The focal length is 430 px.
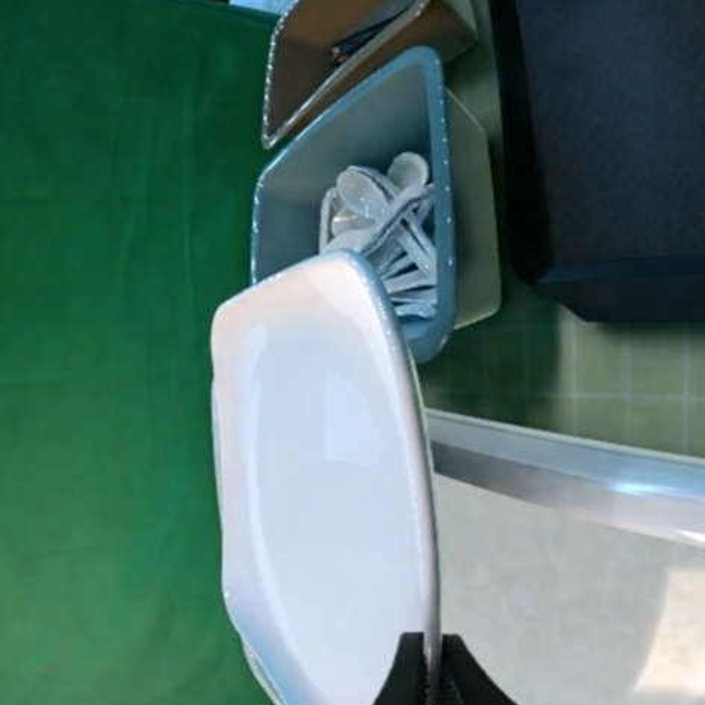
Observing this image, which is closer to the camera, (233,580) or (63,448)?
(233,580)

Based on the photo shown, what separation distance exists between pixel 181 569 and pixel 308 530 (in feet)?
1.19

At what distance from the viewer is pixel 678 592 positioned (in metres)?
0.18

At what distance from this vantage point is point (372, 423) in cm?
12.9

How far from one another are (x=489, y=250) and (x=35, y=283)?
44.0cm

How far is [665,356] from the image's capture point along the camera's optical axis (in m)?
0.20

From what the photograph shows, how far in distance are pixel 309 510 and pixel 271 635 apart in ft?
0.44

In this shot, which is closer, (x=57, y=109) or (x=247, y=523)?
(x=247, y=523)

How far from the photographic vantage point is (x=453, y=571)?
1.131 feet

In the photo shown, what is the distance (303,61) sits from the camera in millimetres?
489

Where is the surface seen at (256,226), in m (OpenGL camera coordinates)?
(-0.114, 0.146, -0.473)

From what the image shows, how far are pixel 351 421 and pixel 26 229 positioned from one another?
0.44 metres

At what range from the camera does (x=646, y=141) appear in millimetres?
199

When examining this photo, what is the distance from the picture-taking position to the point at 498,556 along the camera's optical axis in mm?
304

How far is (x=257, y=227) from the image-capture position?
0.47 meters

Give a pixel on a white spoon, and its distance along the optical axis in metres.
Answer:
(360,200), 0.413 metres

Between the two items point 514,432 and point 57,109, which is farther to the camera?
point 57,109

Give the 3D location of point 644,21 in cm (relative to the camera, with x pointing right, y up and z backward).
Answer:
(19.3, 23.2, -17.8)

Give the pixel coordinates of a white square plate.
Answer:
[336, 399]
